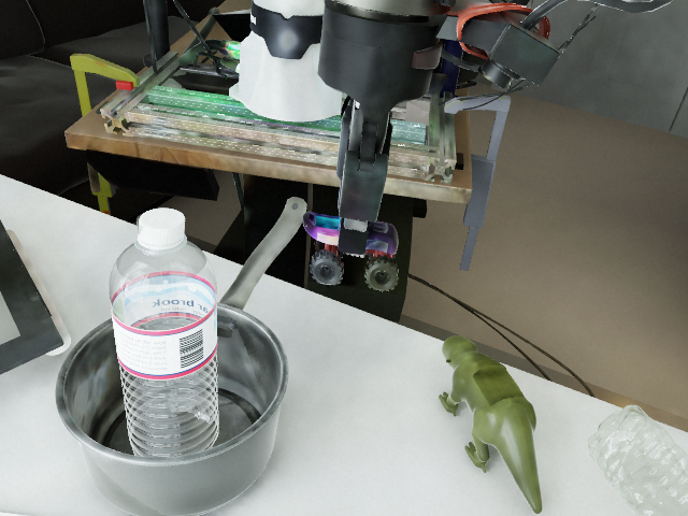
estimated depth of the spot at pixel [448, 261]:
204 centimetres
the crumpled bottle at [647, 445] vs the spot at pixel [504, 274] nearer:
the crumpled bottle at [647, 445]
closer to viewer the toy monster truck at [321, 231] vs the water bottle at [155, 386]:
the water bottle
closest to lens, the green dinosaur at [493, 401] or the spot at pixel [647, 340]:
the green dinosaur at [493, 401]
farther from camera (the spot at pixel [511, 335] vs the spot at pixel [243, 167]):
the spot at pixel [511, 335]
camera depth of the spot at pixel [2, 142]:
152 centimetres
the spot at pixel [329, 296] distance from lens:
146 centimetres
